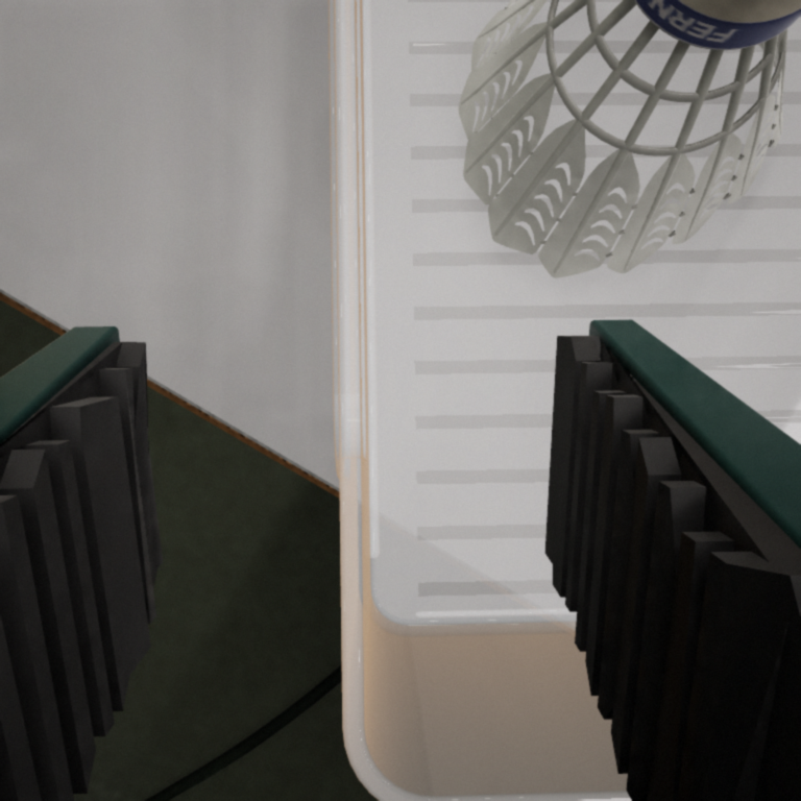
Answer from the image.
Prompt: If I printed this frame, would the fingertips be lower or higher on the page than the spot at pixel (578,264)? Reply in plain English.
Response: The fingertips are lower in the frame.

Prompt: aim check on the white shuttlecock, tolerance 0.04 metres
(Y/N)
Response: N.

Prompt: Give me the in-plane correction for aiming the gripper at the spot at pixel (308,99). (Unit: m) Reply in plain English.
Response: 0.011 metres left and 0.030 metres up, roughly.

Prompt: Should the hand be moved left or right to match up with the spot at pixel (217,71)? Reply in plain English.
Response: For the spot at pixel (217,71), it's left.

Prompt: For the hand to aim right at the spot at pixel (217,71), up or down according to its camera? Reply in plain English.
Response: Shift up, then it points at the spot at pixel (217,71).

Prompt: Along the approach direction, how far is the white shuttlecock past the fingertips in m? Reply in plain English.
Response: 0.037 metres along the approach axis.

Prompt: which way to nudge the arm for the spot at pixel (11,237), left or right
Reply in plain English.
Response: Left, as far as I can tell.

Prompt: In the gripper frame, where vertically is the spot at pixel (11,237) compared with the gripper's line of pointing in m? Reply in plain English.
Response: Estimate: 0.005 metres up.

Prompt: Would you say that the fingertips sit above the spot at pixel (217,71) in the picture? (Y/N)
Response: N.

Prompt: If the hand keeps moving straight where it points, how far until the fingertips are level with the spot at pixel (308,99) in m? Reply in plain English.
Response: That'd be 0.103 metres.

